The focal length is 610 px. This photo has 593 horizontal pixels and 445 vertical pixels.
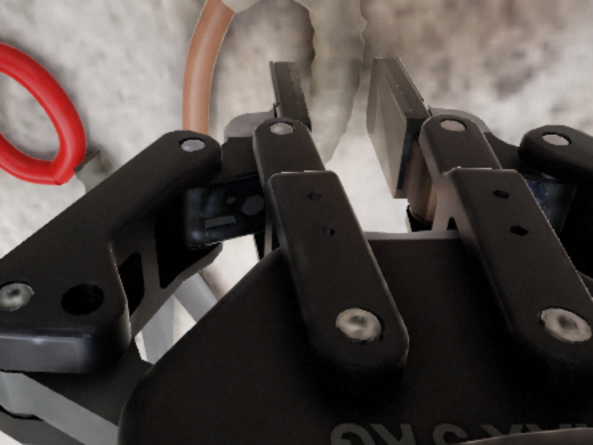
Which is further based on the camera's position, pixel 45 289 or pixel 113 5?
pixel 113 5

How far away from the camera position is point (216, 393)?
2.98 inches

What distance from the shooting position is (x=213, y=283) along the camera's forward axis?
0.776 ft

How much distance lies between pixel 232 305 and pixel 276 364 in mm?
12

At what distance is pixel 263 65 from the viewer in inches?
7.00

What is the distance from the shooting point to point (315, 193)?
0.10 meters

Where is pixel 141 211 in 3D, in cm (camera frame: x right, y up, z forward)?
(-2.6, 0.2, 10.1)

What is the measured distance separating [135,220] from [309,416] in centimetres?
4.4

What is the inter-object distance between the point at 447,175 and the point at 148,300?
0.191 feet

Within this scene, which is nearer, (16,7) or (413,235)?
(413,235)

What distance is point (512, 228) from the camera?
3.76 inches

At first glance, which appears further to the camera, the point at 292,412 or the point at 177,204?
the point at 177,204

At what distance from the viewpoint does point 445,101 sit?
17.9cm

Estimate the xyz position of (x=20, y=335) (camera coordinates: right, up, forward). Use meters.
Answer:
(-0.036, -0.015, 0.079)

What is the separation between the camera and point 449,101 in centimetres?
17.9

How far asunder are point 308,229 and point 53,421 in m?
0.05

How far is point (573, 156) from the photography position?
12.0 centimetres
